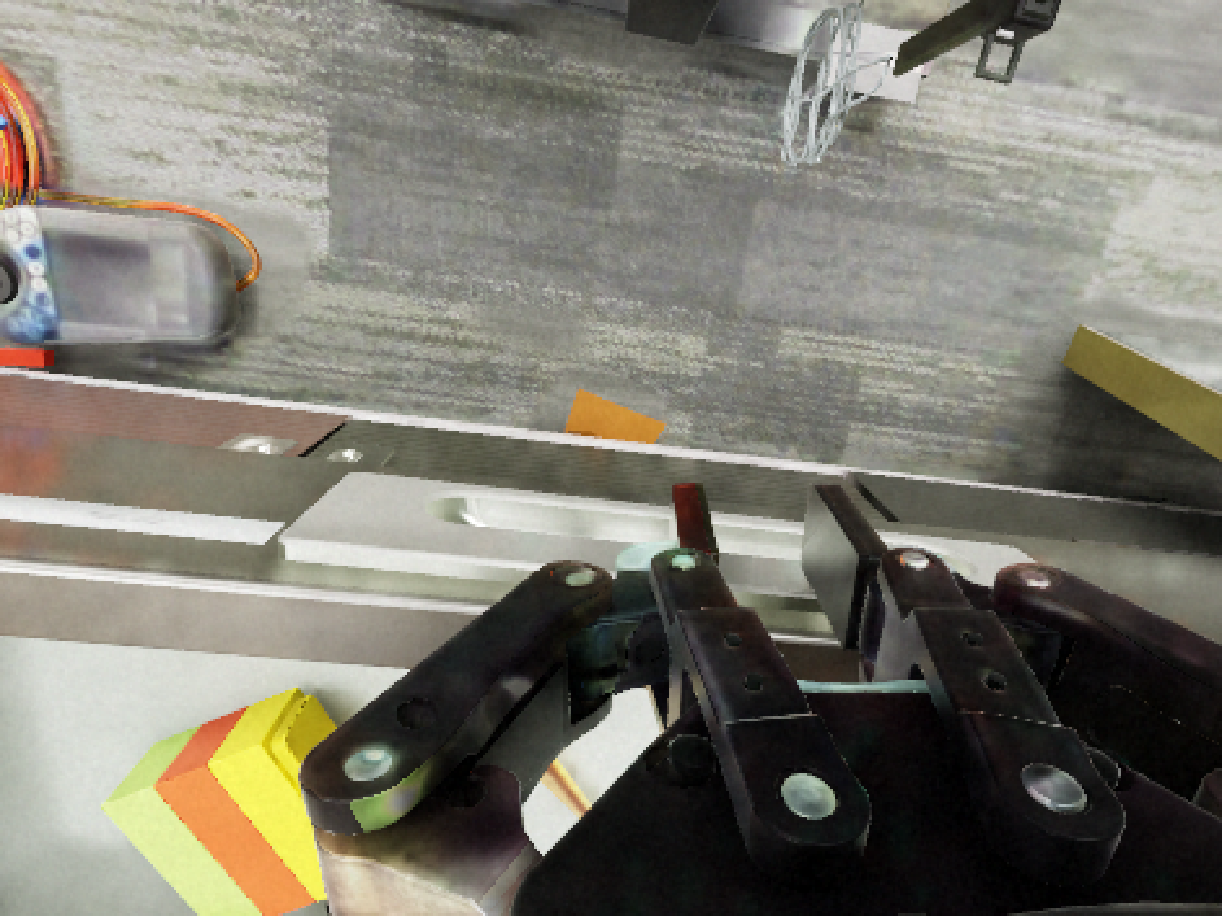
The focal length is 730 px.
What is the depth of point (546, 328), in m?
0.97
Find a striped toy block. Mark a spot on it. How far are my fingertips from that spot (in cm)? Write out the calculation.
Where the fingertips would meet: pixel (750, 521), depth ≈ 17.2 cm
Striped toy block: pixel (276, 888), depth ≈ 24.6 cm
Forward = object depth − fingertip depth = 24.6 − 17.2 = 7.4 cm
Right of the fingertips ≈ -14.8 cm
Down from the fingertips ≈ 12.2 cm
Straight-line distance = √(forward² + right² + down²) = √(7.4² + (-14.8)² + 12.2²) = 20.6 cm
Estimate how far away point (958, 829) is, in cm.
7.8
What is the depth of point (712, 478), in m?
0.79
